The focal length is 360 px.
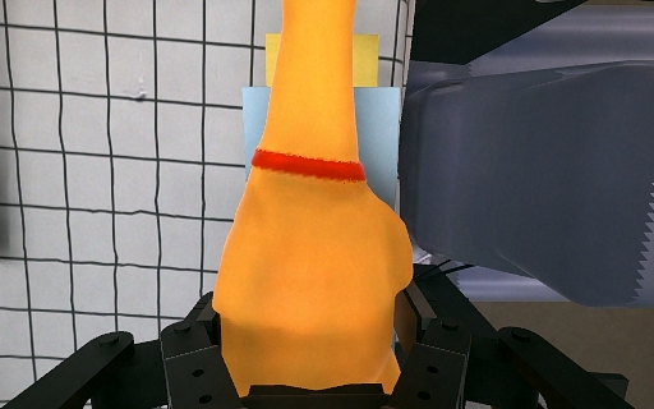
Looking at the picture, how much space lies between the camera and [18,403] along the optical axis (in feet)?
0.248

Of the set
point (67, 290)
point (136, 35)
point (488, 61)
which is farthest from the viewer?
point (488, 61)

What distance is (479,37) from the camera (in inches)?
18.00

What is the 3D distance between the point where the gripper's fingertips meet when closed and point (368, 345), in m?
0.040

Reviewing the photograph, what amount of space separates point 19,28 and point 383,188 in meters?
0.318

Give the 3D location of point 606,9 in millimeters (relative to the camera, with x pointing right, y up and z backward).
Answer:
(478, 334, -609)

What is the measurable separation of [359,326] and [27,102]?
0.330 metres

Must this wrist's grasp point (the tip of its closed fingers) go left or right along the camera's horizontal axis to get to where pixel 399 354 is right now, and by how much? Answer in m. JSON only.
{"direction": "right", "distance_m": 0.080}

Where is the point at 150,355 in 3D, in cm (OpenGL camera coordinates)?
(-5.0, -4.3, -10.0)

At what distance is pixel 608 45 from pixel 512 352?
753 mm

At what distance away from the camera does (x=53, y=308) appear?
1.053ft

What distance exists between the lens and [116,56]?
0.931 feet

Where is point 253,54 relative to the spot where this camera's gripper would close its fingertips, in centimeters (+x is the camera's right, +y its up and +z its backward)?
(-5.5, 16.1, -13.5)

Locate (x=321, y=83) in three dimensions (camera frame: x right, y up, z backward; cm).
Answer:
(-0.2, 4.1, -12.0)

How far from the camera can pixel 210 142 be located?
295mm

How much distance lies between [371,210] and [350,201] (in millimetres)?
11

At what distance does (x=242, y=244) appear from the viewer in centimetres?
11.4

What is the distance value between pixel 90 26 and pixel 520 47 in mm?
638

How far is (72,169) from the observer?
299mm

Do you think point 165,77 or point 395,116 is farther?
point 165,77

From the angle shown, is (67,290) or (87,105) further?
(67,290)

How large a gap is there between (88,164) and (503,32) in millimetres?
469

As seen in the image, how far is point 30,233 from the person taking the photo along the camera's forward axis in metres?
0.308

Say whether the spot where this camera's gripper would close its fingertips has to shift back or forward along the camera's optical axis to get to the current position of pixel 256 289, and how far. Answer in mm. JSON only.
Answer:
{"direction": "back", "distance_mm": 41}

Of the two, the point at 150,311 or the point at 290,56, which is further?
the point at 150,311

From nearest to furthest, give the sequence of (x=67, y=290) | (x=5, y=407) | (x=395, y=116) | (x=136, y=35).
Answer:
1. (x=5, y=407)
2. (x=395, y=116)
3. (x=136, y=35)
4. (x=67, y=290)

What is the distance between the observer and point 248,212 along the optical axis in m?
0.119
